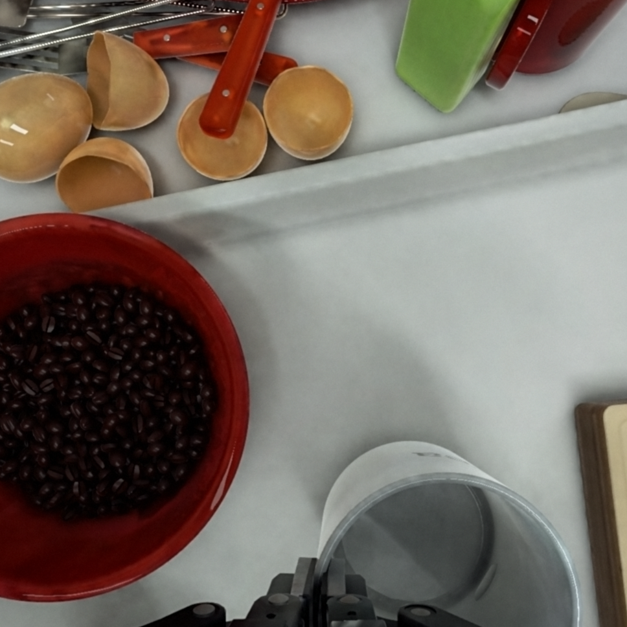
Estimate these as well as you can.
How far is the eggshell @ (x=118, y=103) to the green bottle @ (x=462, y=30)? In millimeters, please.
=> Around 164 mm, point to point.
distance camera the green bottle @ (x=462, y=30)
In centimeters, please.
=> 24.7 cm or so.
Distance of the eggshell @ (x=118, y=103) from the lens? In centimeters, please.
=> Its depth is about 27.9 cm.
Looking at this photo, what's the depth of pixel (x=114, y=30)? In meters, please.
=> Estimated at 0.308 m.
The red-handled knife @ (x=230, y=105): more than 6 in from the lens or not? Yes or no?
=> Yes.
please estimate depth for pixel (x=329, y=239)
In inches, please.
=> Looks like 11.8 in.
